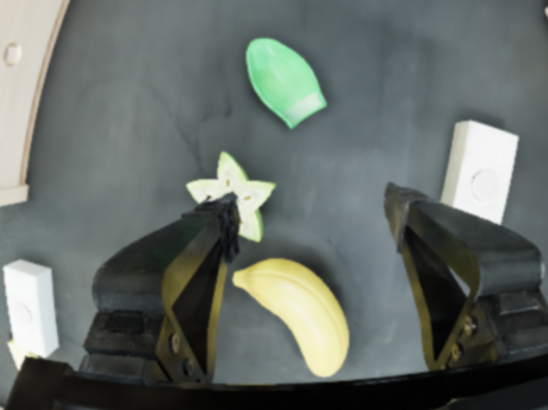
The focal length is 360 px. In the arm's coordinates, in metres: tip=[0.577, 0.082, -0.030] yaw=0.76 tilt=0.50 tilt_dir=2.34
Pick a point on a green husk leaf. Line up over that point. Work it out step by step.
Green husk leaf: pixel (281, 77)
Where the gripper would land: (308, 183)
Gap right in the image ≈ -0.012 m
Gap up in the image ≈ 0.064 m
Image right, in the arm's axes = (cos(yaw), sin(yaw)) = (cos(0.76), sin(0.76)) = (0.725, 0.689)
Image up, in the arm's axes = (-sin(yaw), cos(yaw)) = (-0.689, 0.725)
Move = gap right × image right + gap up × image up = -0.012 × (0.725, 0.689) + 0.064 × (-0.689, 0.725) = (-0.053, 0.038) m
Goal = tip + move = (0.577, 0.082) + (-0.053, 0.038) = (0.524, 0.120) m
Distance to move = √((-0.053)² + 0.038²) = 0.065 m
Lined up already (within 0.02 m)? 0.065 ≥ 0.02, so no
